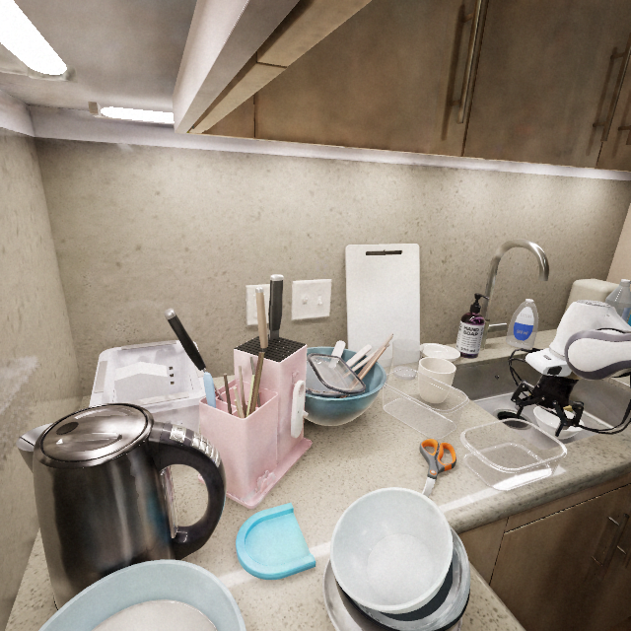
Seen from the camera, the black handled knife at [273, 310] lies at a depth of 71.9 cm.
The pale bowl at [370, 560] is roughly 15.0 cm across.
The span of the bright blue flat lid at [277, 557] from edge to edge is 10.5 cm.
